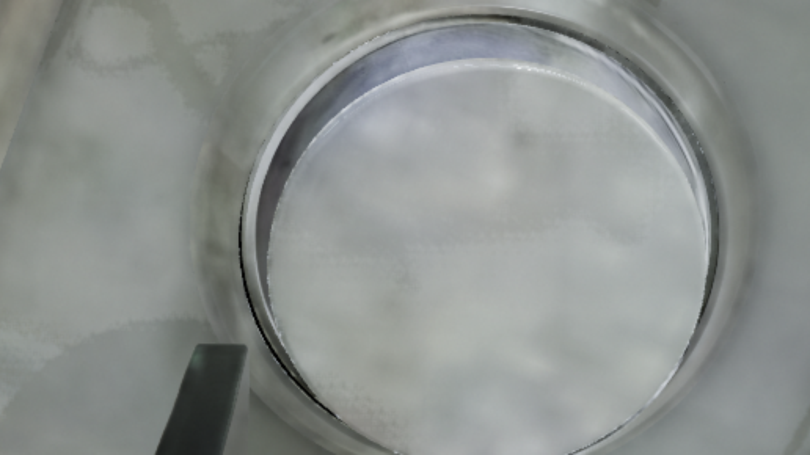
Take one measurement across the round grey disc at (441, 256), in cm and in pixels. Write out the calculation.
Actual size ≈ 8.0 cm
Endpoints: (268, 256), (706, 256)
Size in pixels = 706 − 268 = 438 px
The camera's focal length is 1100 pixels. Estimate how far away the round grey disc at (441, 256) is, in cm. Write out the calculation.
Distance = focal length × actual size / size in pixels = 1100 × 8.0 / 438 = 20.1 cm
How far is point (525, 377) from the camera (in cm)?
20.6
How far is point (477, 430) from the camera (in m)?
0.21
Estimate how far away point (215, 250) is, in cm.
23.5
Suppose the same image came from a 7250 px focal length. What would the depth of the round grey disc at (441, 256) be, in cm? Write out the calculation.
Distance = focal length × actual size / size in pixels = 7250 × 8.0 / 438 = 132.4 cm
